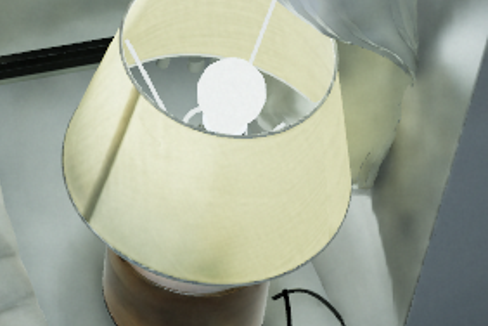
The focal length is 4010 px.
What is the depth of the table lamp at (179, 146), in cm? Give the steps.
Physical size ≈ 25.7 cm
Opposite edges: (91, 79), (320, 254)
Apparent size = sqrt((320 - 91)^2 + (254 - 79)^2) = 288 px
Depth = focal length * physical size / apparent size = 4010 * 25.7 / 288 = 357.8 cm
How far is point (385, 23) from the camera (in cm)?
339.6
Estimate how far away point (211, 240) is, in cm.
350.3
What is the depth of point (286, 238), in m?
3.523
